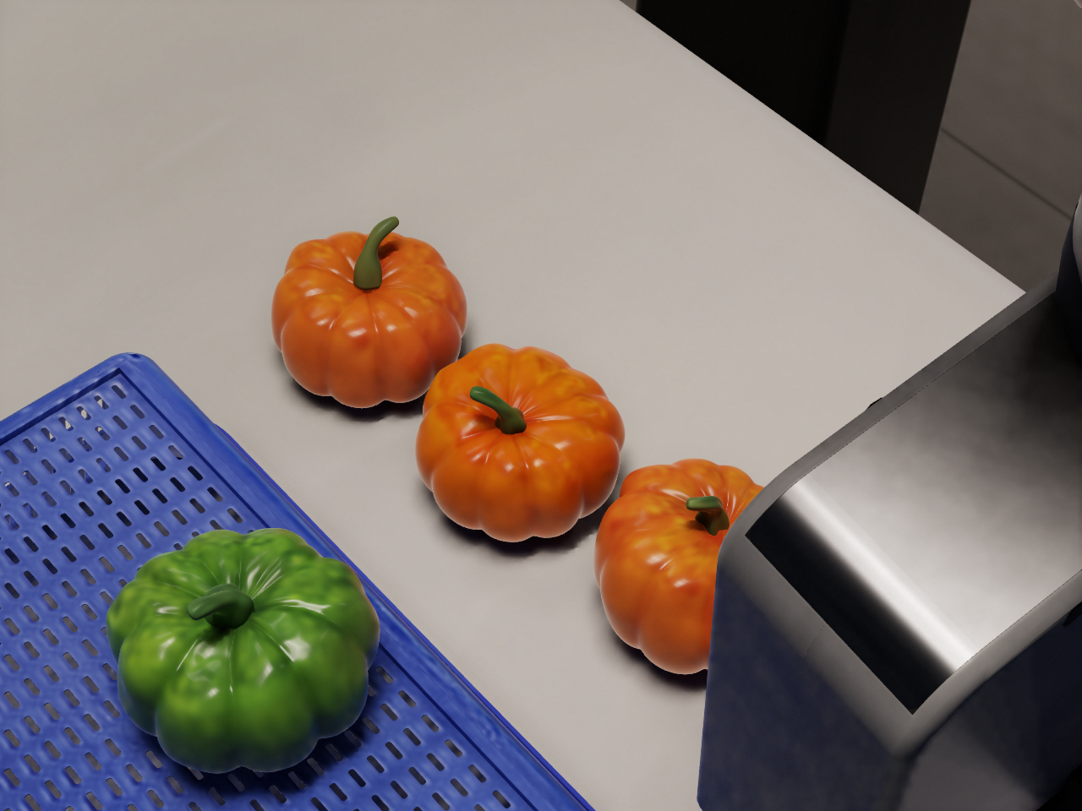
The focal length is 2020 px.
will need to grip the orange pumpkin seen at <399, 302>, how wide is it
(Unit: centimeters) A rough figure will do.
Approx. 8cm
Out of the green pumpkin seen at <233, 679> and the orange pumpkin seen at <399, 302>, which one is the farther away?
The orange pumpkin
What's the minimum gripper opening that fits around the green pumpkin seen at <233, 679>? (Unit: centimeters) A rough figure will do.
Approx. 8cm
